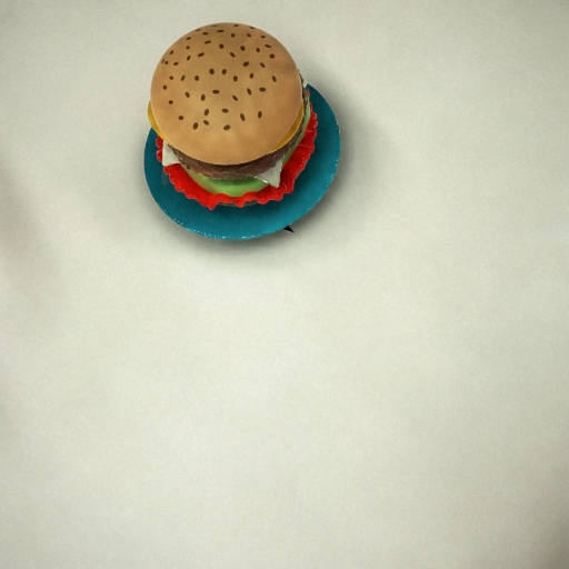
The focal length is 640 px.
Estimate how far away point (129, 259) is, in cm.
31.5
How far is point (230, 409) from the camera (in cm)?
28.4
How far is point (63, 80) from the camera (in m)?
0.36
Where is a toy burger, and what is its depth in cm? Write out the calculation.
Location: (243, 109)
Edges: (211, 24), (251, 204)
Apparent span = √((251 - 211)² + (204 - 24)²) = 184 px
True span ≈ 7.9 cm
Depth = focal length × true span / apparent span = 640 × 7.9 / 184 = 27.5 cm
